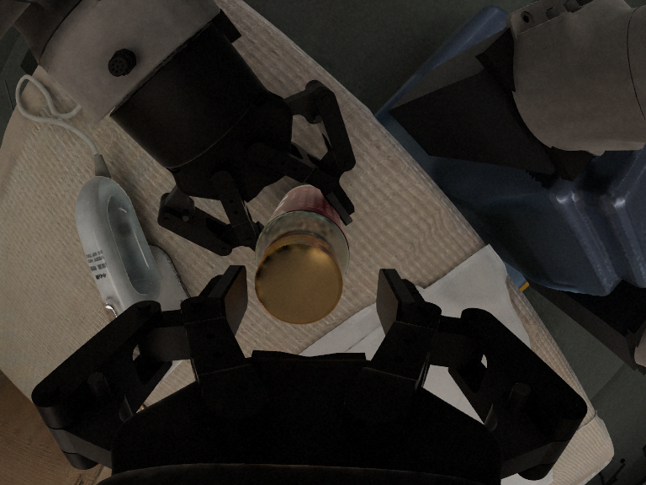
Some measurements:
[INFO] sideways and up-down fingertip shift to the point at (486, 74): right 0.171 metres; up 0.146 metres
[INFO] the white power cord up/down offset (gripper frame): up 0.090 metres
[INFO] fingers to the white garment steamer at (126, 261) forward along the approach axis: 0.130 metres
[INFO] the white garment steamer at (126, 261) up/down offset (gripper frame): down 0.036 metres
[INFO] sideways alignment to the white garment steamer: left 0.185 metres
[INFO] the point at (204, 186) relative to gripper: left 0.066 metres; up 0.042 metres; forward 0.053 metres
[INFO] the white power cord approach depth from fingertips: 0.123 metres
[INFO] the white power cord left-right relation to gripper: left
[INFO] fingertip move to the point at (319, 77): right 0.004 metres; up 0.127 metres; forward 0.165 metres
